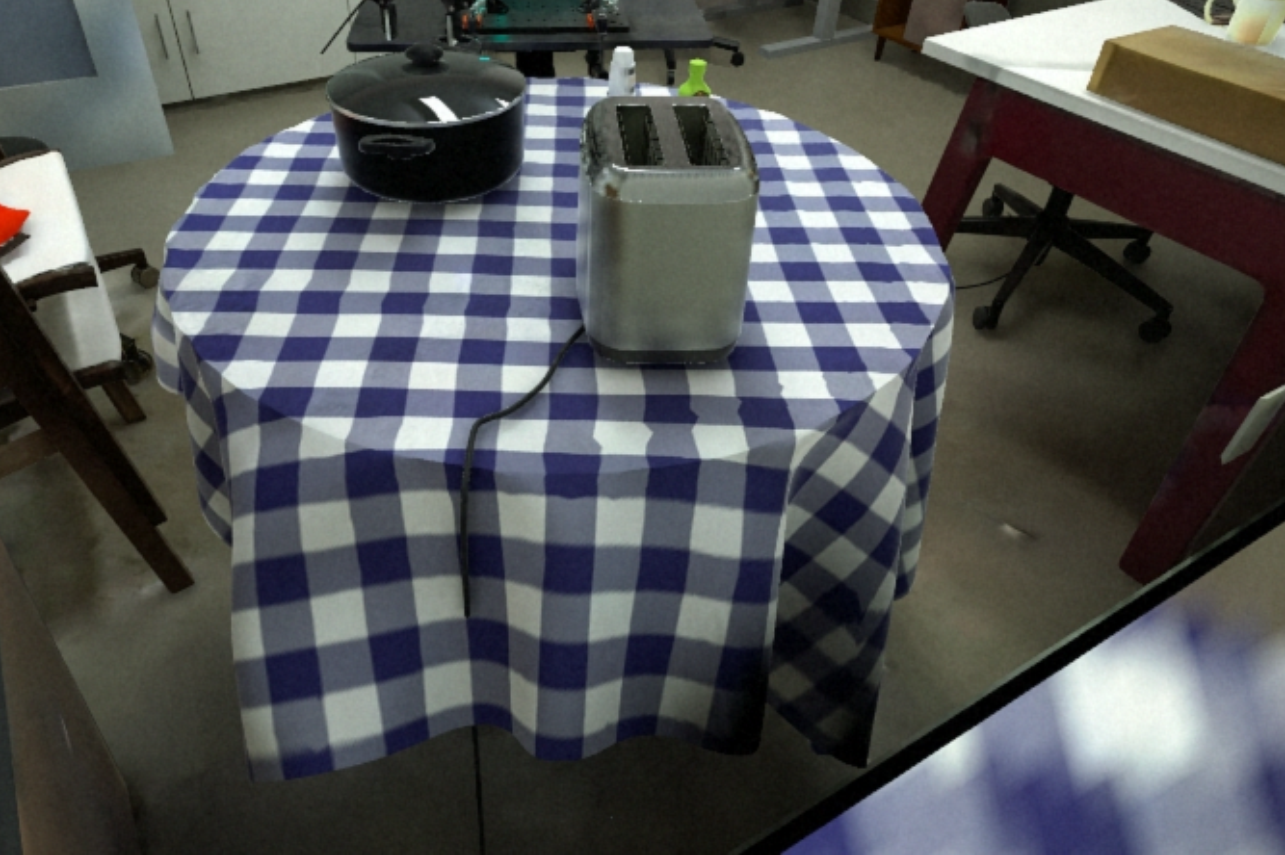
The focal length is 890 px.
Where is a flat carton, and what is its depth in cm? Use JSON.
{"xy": [1199, 66], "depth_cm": 130.3}
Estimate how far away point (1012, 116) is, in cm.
152.9
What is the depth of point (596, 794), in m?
1.289
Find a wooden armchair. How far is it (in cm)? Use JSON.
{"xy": [14, 384], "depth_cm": 120.5}
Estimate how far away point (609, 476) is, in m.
0.743
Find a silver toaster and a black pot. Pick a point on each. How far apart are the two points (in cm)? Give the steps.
Silver toaster: pixel (646, 168), depth ≈ 76.2 cm
Black pot: pixel (488, 153), depth ≈ 107.4 cm
Offset across the image ≈ 19.2 cm
Depth offset = 107.4 - 76.2 = 31.2 cm
Total distance = √(offset across the image² + depth offset²) = √(19.2² + 31.2²) = 36.6 cm
